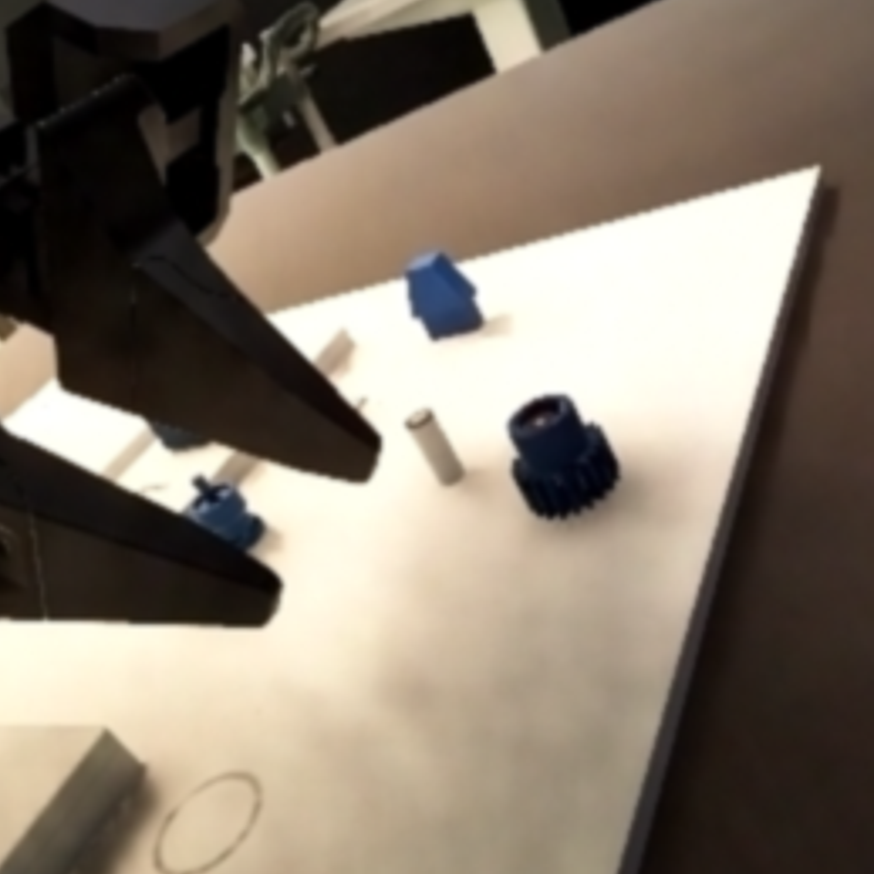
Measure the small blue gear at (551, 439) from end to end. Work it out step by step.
Real span ≈ 2.6 cm
Endpoints: (532, 401), (584, 506)
Apparent span = √((584 - 532)² + (506 - 401)²) = 117 px
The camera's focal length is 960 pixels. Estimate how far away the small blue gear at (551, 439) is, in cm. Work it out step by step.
Distance = focal length × real span / apparent span = 960 × 2.6 / 117 = 21.3 cm
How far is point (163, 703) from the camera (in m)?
0.217
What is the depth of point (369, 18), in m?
1.536
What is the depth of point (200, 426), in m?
0.182
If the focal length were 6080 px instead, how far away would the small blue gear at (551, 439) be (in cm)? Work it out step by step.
Distance = focal length × real span / apparent span = 6080 × 2.6 / 117 = 135.1 cm
